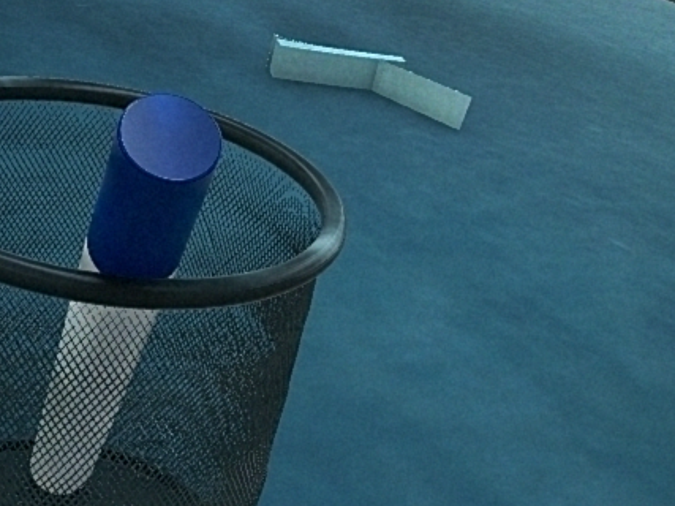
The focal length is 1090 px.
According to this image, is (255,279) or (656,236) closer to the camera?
(255,279)

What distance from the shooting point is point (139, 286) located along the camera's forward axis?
161mm

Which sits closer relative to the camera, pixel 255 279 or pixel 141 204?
pixel 141 204

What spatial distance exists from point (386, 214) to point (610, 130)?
0.25m

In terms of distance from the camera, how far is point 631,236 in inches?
20.46

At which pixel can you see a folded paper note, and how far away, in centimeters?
(411, 86), 61.4 centimeters

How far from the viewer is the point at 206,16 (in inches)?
27.17

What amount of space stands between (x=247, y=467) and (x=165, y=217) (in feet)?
0.23

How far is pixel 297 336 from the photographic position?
20.0cm

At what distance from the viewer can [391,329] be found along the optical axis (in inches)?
14.99

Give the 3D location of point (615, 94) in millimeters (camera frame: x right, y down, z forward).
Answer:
(186, -106, 755)

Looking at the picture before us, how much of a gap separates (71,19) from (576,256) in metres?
0.32

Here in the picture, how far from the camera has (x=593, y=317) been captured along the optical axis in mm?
430

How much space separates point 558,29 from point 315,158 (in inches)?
17.85

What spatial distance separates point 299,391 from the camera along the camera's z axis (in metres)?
0.33

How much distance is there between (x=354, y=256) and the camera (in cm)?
42.7

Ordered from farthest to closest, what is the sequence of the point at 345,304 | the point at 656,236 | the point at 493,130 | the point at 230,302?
the point at 493,130 → the point at 656,236 → the point at 345,304 → the point at 230,302

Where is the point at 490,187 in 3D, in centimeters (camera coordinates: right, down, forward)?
(7.3, -3.1, 53.4)
